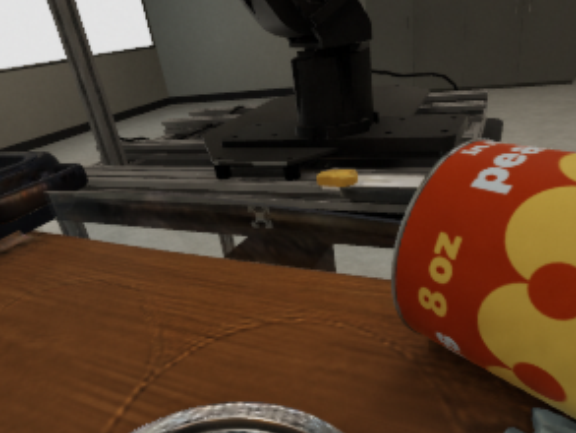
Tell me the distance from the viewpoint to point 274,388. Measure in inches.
approximately 5.5 inches
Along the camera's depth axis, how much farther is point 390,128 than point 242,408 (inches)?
approximately 8.3 inches
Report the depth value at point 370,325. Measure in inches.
approximately 6.3 inches
